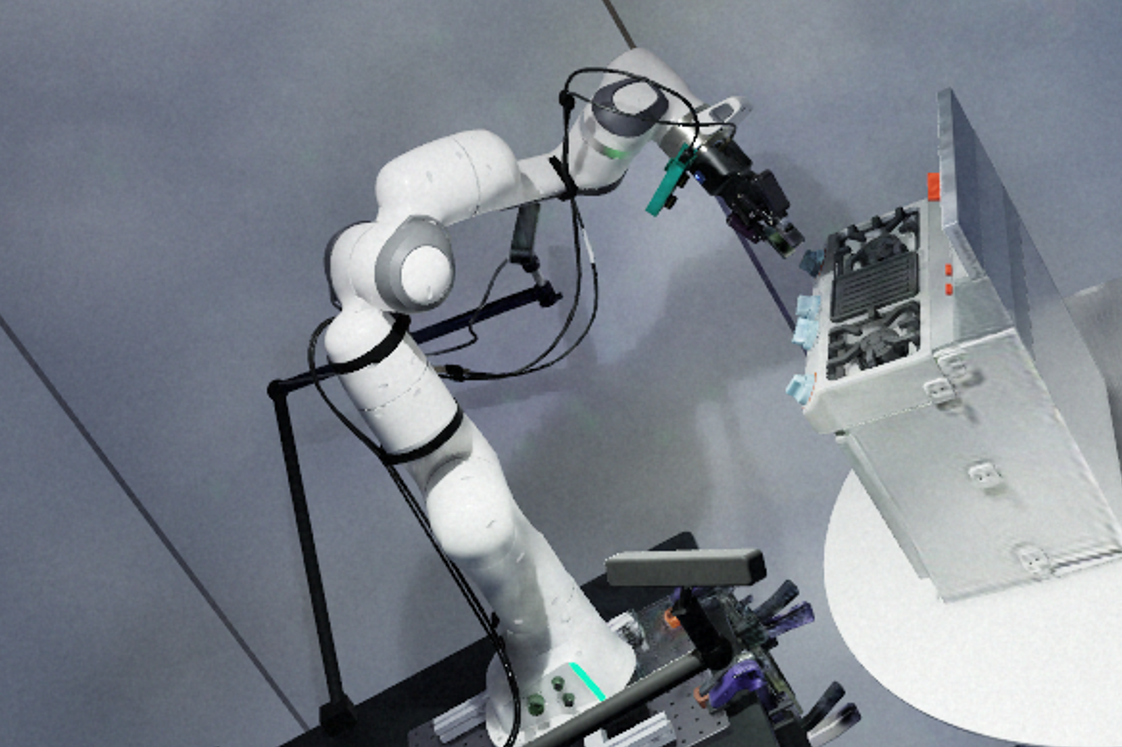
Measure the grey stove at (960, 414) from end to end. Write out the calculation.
Actual size ≈ 52.6 cm
Endpoints: (860, 222), (1047, 581)
Size in the image = √((1047 - 860)² + (581 - 222)²) = 405 px
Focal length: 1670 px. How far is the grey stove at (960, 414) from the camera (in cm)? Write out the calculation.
Distance = focal length × actual size / size in the image = 1670 × 52.6 / 405 = 216.9 cm
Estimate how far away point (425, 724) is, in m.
2.462
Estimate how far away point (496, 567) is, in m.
2.128
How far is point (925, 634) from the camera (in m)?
2.141
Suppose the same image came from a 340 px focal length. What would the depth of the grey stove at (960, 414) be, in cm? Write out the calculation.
Distance = focal length × actual size / size in the image = 340 × 52.6 / 405 = 44.2 cm
